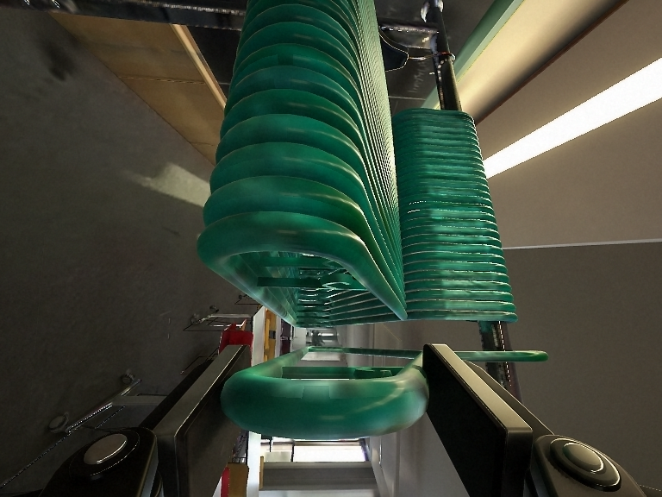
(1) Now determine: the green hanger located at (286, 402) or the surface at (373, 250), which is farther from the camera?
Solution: The surface at (373, 250) is the more distant one.
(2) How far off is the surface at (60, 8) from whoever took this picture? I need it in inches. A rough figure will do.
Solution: Its depth is about 15 in.
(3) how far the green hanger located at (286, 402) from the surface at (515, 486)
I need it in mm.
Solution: About 45 mm, straight-line.
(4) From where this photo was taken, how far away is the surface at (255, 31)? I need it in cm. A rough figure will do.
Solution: That's 8 cm.
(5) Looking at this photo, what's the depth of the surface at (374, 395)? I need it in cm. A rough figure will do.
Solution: Maybe 4 cm.
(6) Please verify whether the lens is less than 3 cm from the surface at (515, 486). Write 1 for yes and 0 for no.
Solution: 0
